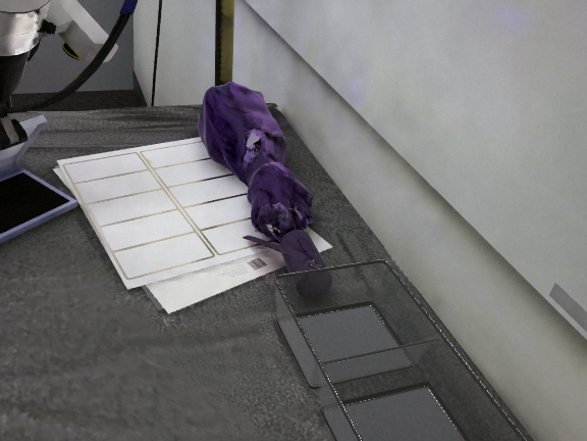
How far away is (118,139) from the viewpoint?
86.7 cm

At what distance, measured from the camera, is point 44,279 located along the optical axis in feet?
2.00

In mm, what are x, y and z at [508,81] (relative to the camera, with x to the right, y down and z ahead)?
(167, -109, 478)

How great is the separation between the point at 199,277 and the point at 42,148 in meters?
0.34

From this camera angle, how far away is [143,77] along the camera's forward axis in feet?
8.00

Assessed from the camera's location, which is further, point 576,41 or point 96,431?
point 96,431

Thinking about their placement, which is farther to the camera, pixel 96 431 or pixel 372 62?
pixel 372 62

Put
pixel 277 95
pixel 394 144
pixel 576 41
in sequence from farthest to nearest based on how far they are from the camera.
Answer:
pixel 277 95, pixel 394 144, pixel 576 41

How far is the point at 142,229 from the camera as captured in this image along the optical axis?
2.264 ft

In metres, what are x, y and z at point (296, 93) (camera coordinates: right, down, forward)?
(0.004, -0.198, 0.940)

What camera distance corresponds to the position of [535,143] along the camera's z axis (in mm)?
458

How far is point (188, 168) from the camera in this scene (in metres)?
0.81

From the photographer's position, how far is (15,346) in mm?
532

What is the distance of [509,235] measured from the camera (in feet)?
1.62

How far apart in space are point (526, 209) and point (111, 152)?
563 mm

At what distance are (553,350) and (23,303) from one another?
1.575 feet

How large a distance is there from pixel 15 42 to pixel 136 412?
1.040 feet
